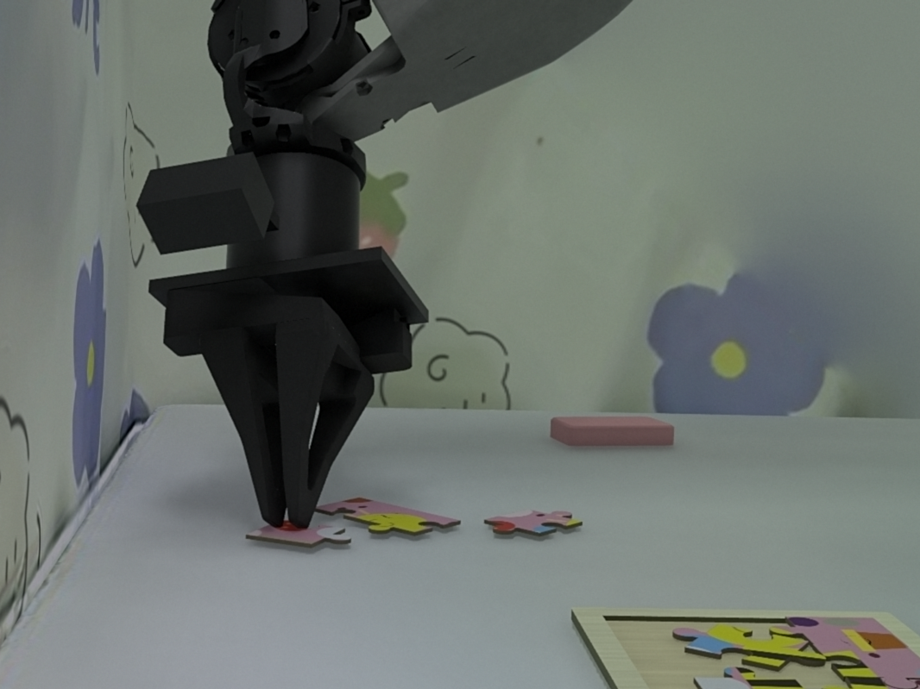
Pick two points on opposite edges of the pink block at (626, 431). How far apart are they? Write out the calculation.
Physical span: about 6.7 cm
Edge pixels: (550, 431), (674, 431)
Span in pixels = 674 - 550 = 124 px
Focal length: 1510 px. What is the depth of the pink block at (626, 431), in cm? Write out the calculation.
Distance = focal length * physical span / span in pixels = 1510 * 6.7 / 124 = 81.6 cm
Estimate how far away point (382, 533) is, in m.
0.606
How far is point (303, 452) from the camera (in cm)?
59.9
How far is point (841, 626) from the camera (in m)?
0.485
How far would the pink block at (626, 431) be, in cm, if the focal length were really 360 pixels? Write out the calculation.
Distance = focal length * physical span / span in pixels = 360 * 6.7 / 124 = 19.5 cm
